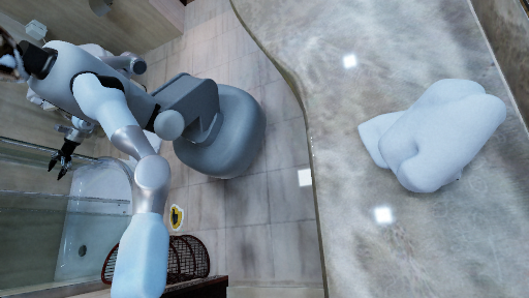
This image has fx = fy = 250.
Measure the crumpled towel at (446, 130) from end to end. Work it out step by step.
Real size ~ 21.9 cm
Opposite edges: (381, 167), (501, 100)
Size in pixels = sqrt((501 - 381)**2 + (167 - 100)**2) = 137 px
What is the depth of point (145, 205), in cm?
60.5
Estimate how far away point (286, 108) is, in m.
1.60
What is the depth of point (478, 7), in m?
0.51
